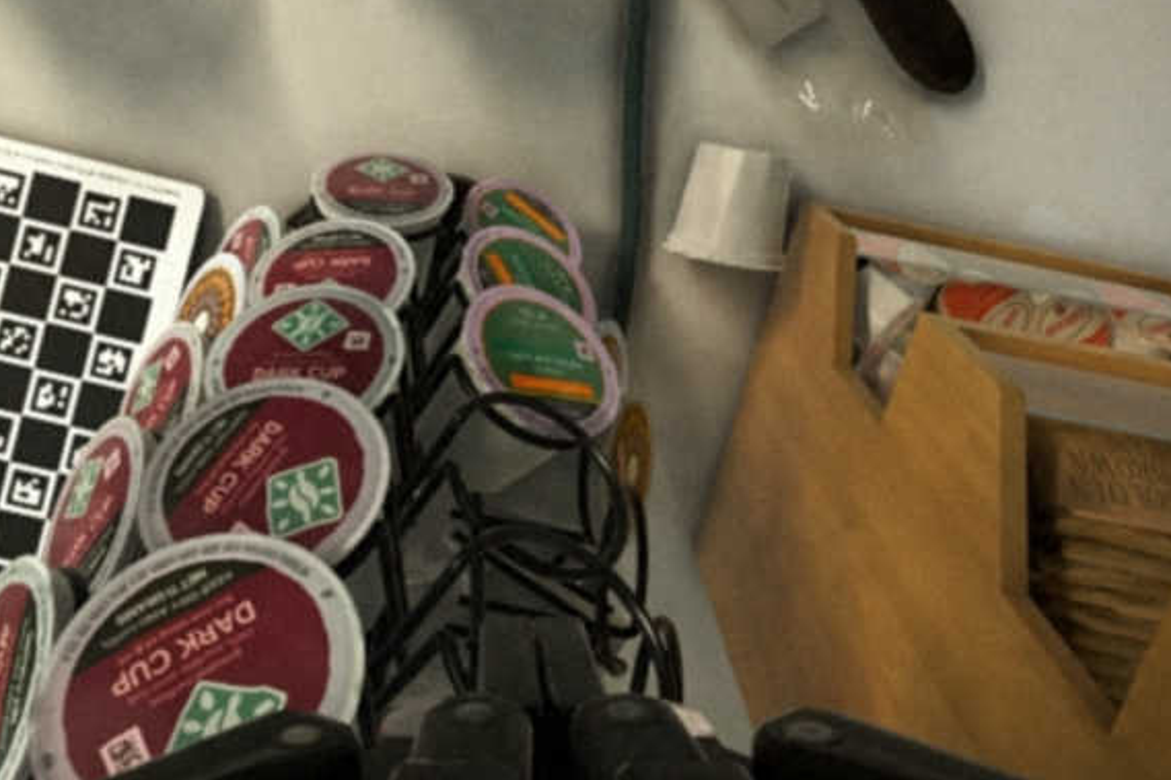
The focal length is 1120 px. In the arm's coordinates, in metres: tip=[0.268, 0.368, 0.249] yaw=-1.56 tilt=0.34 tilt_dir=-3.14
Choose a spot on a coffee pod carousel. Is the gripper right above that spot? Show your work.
Coffee pod carousel: pixel (398, 632)
Where the gripper would land: (505, 313)
Gap right in the picture ≈ -0.024 m
Gap up in the picture ≈ -0.025 m
Picture right, in the arm's axes = (cos(yaw), sin(yaw)) = (cos(-1.56), sin(-1.56)) = (0.011, -1.000)
Picture up, in the arm's axes = (-sin(yaw), cos(yaw)) = (1.000, 0.011)
Move = gap right × picture right + gap up × picture up = -0.024 × (0.011, -1.000) + (-0.025) × (1.000, 0.011) = (-0.025, 0.024) m
New position = tip + move = (0.268, 0.368) + (-0.025, 0.024) = (0.243, 0.392) m
Length of the move = √((-0.025)² + 0.024²) = 0.035 m
Lined up (within 0.02 m)? 0.035 ≥ 0.02, so no
